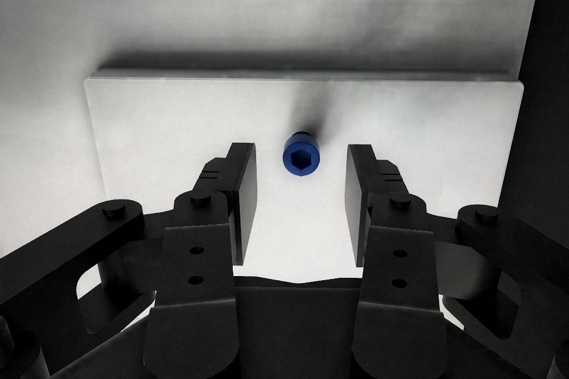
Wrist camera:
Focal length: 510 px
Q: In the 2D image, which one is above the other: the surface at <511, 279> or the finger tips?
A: the finger tips
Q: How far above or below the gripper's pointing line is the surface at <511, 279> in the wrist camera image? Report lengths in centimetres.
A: 7.2 cm down
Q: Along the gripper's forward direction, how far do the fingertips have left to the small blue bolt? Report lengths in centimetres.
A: 2.1 cm
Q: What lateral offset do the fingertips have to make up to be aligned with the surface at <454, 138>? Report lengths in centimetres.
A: 5.4 cm right
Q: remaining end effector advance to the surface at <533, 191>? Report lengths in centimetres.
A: 5.1 cm
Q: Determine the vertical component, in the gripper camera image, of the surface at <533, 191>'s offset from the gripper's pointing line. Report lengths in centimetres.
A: 2.7 cm down
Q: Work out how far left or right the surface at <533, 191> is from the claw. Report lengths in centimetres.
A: 9.6 cm right
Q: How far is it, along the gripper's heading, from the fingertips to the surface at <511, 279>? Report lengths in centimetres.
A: 5.1 cm
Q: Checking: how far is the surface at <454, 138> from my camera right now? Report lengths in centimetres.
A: 18.2 cm
